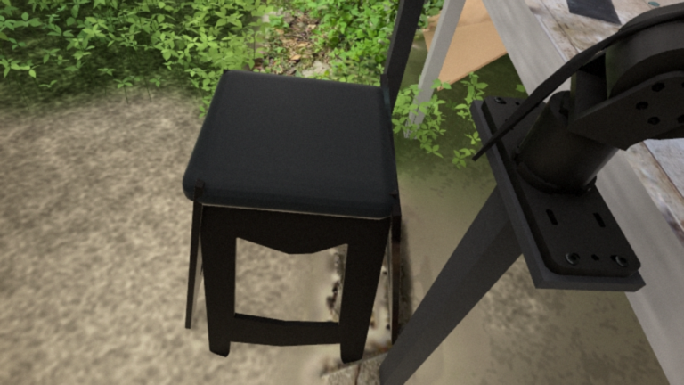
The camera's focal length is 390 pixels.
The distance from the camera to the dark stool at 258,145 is 22.9 inches.
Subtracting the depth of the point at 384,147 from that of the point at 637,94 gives -14.9 inches.
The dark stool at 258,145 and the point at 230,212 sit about 4.2 inches from each other.
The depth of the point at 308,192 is 21.4 inches.
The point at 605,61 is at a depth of 11.7 inches.
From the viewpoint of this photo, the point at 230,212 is 22.6 inches away.
